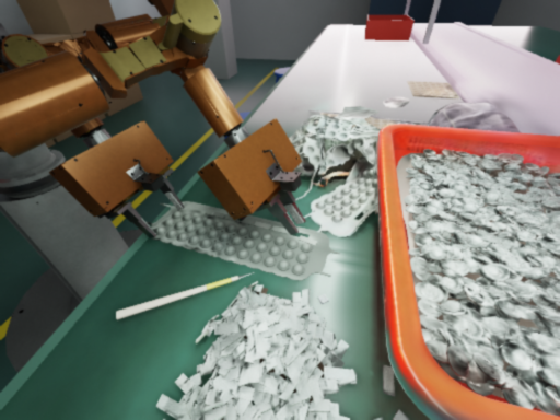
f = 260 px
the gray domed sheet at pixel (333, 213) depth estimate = 50 cm
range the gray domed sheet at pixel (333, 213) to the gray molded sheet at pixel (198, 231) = 25 cm
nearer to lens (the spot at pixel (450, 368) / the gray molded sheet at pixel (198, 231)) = the spot at pixel (450, 368)
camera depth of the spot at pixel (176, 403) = 27 cm
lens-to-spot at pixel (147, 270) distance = 41 cm
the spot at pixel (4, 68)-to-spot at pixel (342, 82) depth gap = 81 cm
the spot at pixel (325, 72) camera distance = 130 cm
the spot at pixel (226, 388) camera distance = 27 cm
